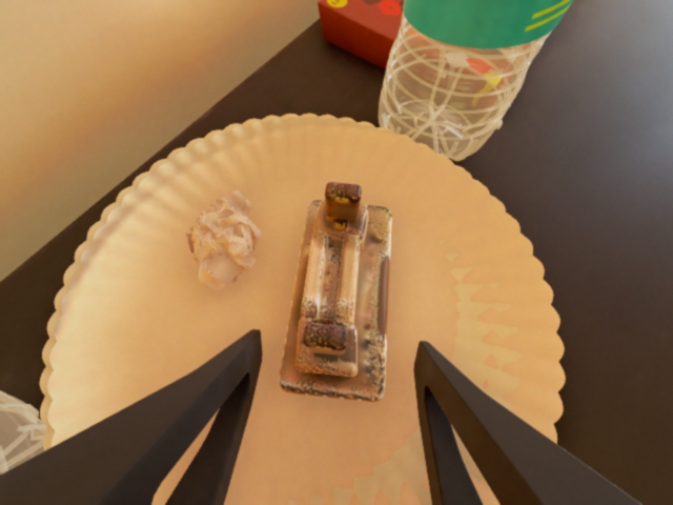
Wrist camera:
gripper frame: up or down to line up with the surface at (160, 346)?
down
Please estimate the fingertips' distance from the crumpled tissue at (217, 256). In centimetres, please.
5.8
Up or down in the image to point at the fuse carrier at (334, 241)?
up
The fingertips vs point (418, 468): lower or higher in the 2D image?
higher
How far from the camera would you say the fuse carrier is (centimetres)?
11.6
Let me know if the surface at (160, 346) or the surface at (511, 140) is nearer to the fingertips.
surface at (160, 346)
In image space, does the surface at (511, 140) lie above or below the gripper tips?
above
